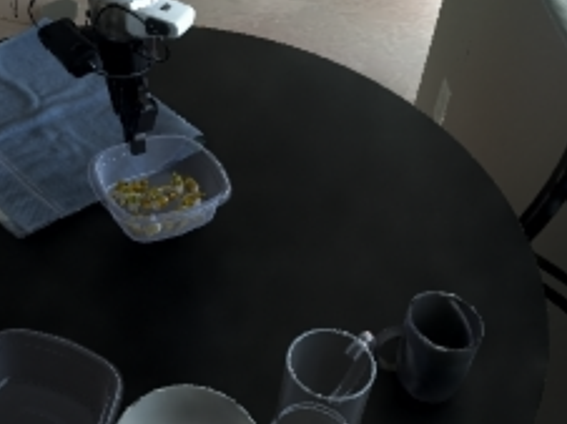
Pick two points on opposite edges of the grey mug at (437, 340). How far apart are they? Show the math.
Physical span ≈ 11.9 cm
Edges: (399, 379), (471, 307)
Span in pixels = √((471 − 399)² + (379 − 307)²) = 102 px
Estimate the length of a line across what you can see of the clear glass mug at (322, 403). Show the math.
Physical span ≈ 8.3 cm
Edges: (278, 393), (361, 413)
Span in pixels = √((361 − 278)² + (413 − 393)²) = 85 px
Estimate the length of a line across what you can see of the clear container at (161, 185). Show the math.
Physical span ≈ 17.3 cm
Edges: (102, 205), (221, 165)
Span in pixels = √((221 − 102)² + (205 − 165)²) = 126 px
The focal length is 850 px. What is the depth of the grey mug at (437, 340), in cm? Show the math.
Distance = focal length × physical span ÷ span in pixels = 850 × 11.9 ÷ 102 = 99.2 cm
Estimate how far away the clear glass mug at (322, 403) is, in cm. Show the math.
Distance = focal length × physical span ÷ span in pixels = 850 × 8.3 ÷ 85 = 83.0 cm
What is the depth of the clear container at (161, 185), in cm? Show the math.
Distance = focal length × physical span ÷ span in pixels = 850 × 17.3 ÷ 126 = 116.7 cm
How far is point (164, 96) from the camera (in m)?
1.409
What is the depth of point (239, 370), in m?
1.012
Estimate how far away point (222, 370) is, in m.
1.010
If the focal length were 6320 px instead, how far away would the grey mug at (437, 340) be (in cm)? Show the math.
Distance = focal length × physical span ÷ span in pixels = 6320 × 11.9 ÷ 102 = 737.3 cm
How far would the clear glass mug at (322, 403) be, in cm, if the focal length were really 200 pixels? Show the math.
Distance = focal length × physical span ÷ span in pixels = 200 × 8.3 ÷ 85 = 19.5 cm
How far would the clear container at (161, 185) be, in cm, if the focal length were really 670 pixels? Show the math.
Distance = focal length × physical span ÷ span in pixels = 670 × 17.3 ÷ 126 = 92.0 cm
